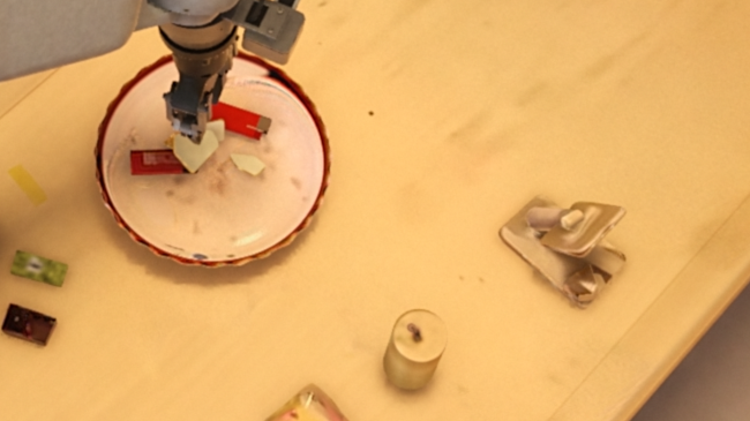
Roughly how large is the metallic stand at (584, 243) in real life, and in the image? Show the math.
Physical size: about 10.9 cm
Opposite edges: (532, 198), (617, 272)
Size in the image = sqrt((617 - 532)^2 + (272 - 198)^2) = 113 px
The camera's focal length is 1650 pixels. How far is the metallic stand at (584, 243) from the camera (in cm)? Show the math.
Distance from the camera = focal length * physical size / size in the image = 1650 * 10.9 / 113 = 159.2 cm
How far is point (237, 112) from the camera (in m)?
1.628
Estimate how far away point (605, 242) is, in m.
1.618
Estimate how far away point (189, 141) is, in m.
1.606
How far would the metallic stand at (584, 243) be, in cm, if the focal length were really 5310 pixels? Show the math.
Distance from the camera = focal length * physical size / size in the image = 5310 * 10.9 / 113 = 512.2 cm
